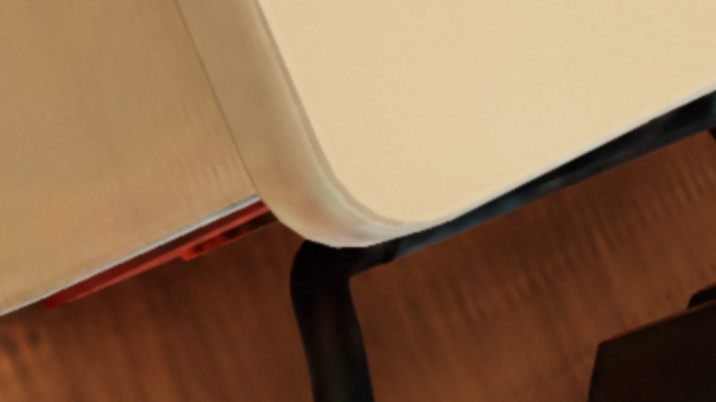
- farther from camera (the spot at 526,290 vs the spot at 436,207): the spot at 526,290
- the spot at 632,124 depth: 10 cm
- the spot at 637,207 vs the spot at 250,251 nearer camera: the spot at 250,251
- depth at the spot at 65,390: 18 cm
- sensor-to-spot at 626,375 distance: 16 cm
